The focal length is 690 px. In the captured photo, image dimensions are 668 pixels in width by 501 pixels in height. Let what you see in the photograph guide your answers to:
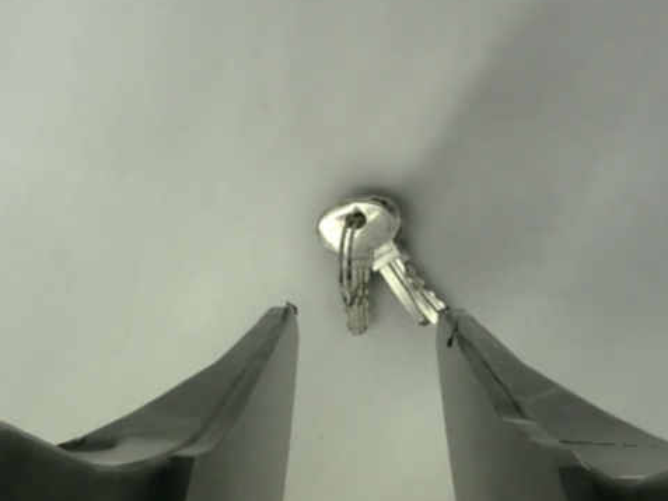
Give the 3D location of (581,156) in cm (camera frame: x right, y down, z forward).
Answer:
(6.4, -2.4, 17.6)

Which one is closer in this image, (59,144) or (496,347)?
(496,347)

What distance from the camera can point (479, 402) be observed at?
10.3 centimetres

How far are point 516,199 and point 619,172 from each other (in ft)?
0.09

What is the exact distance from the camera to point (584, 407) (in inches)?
3.54

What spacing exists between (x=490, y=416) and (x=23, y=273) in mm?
154

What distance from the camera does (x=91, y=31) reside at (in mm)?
167

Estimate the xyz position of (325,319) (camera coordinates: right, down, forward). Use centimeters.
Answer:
(-0.2, 2.0, 20.2)

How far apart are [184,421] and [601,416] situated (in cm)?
5.2

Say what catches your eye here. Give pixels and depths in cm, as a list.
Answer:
- silver keys (366, 237): 18.0 cm

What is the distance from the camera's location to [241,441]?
0.301 ft

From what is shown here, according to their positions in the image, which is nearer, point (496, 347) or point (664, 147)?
point (496, 347)

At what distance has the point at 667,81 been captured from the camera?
16.6cm

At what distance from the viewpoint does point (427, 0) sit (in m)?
0.16

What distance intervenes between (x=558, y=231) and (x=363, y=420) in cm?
8.5

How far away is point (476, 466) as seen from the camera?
10.8 cm

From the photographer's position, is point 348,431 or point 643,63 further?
point 348,431

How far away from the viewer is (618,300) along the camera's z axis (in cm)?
19.5
